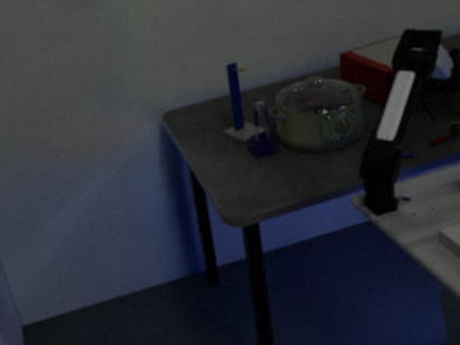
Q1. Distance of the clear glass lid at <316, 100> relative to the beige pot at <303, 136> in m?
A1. 0.11

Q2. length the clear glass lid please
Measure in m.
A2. 0.23

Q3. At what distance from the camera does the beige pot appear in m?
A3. 1.78

